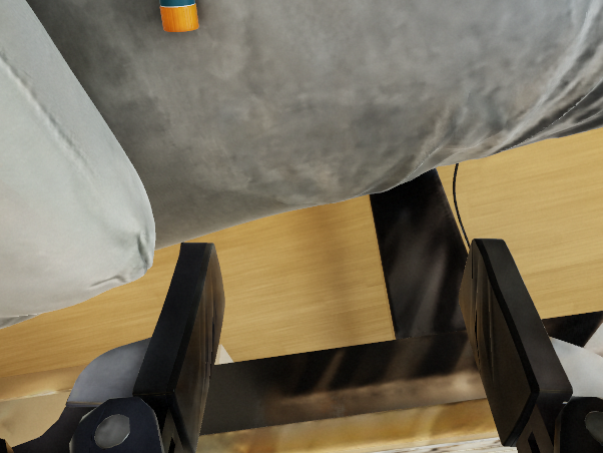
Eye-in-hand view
**Question:** my fingertips and pixel 15,120: how far apart?
**Answer:** Roughly 27.8 cm

**Question:** How far are the tips of the gripper jaws from pixel 11,45?
**Answer:** Roughly 30.1 cm

**Question:** Which direction, left or right, aligns the end effector with pixel 12,263?
**Answer:** Left

**Question:** How far must the jaws travel forward to reach the level of pixel 12,263?
**Answer:** Roughly 14.5 cm

